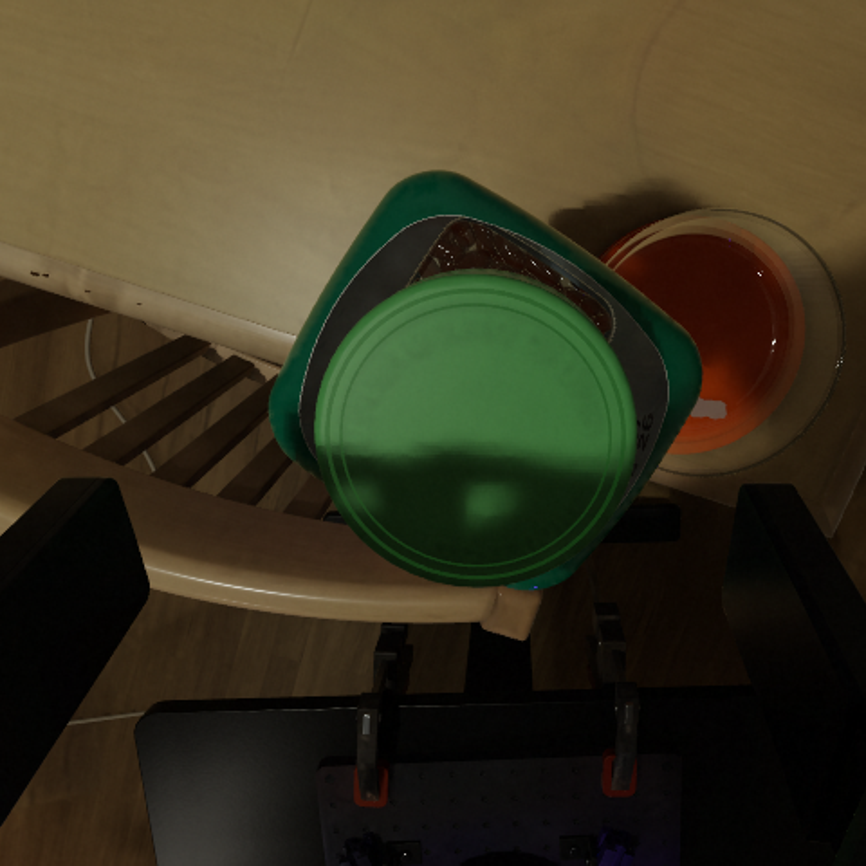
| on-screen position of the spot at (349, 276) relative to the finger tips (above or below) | Above. |
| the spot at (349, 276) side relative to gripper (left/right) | Left. |
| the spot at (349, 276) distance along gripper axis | 5 cm. |
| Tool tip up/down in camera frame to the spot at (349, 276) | Up. |
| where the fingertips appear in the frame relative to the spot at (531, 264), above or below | Below. |
